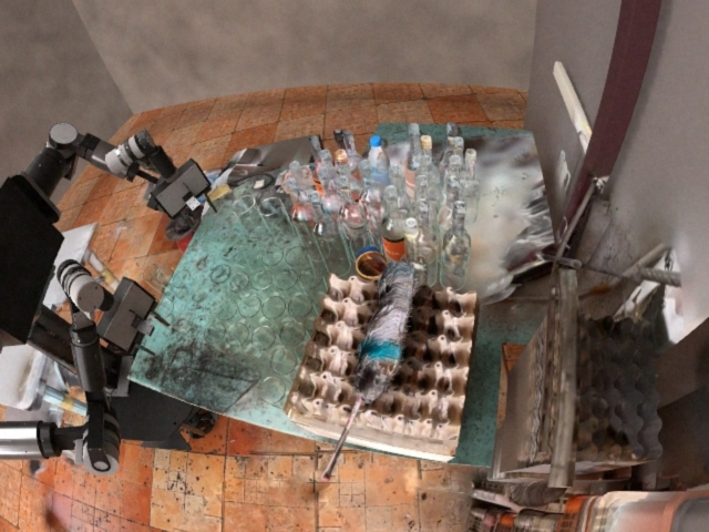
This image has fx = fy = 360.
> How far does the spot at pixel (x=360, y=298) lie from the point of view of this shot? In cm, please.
68.0 centimeters
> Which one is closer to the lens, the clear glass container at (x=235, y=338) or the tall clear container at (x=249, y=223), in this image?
the clear glass container
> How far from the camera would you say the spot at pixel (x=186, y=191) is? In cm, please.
83.6 centimeters
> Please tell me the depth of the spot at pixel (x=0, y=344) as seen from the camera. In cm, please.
50.8 centimeters
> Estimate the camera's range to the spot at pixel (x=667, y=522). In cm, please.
18.1 centimeters
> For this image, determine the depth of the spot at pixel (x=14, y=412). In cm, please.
107.3 centimeters
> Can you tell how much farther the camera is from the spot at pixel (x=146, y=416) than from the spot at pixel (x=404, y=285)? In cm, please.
51.6 centimeters
